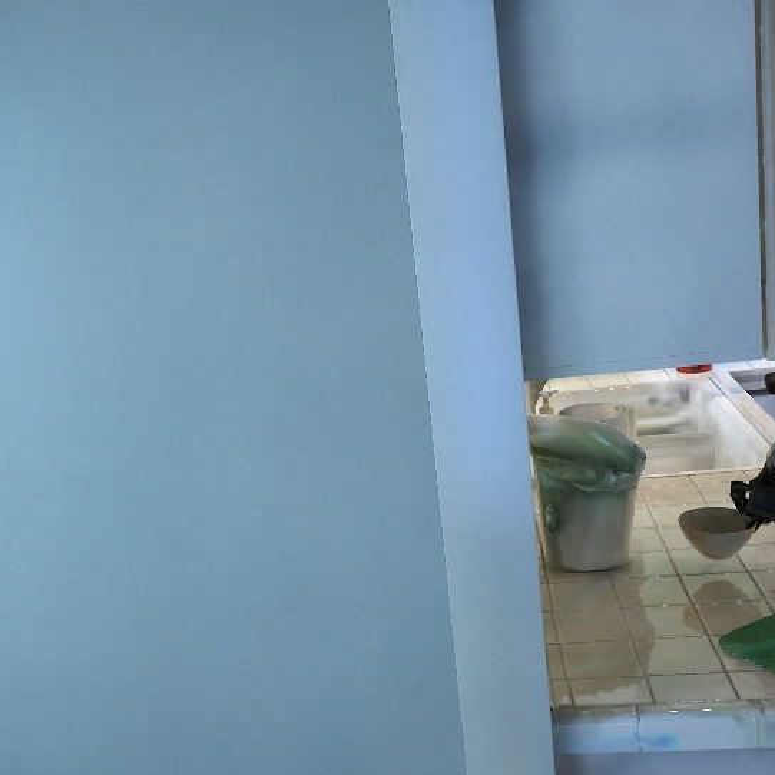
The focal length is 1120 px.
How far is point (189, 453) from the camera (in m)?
1.470
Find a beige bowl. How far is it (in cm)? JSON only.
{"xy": [725, 532], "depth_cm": 193.6}
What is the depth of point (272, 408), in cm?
143.6
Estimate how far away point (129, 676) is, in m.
1.575
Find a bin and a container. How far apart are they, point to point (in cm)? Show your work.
Bin: at (598, 547), depth: about 195.5 cm
Container: at (622, 482), depth: about 188.6 cm
Gap across the image: about 12.1 cm
Depth gap = 195.5 - 188.6 = 6.9 cm
Straight-line distance = sqrt(gap across the image^2 + depth gap^2) = sqrt(12.1^2 + 6.9^2) = 13.9 cm
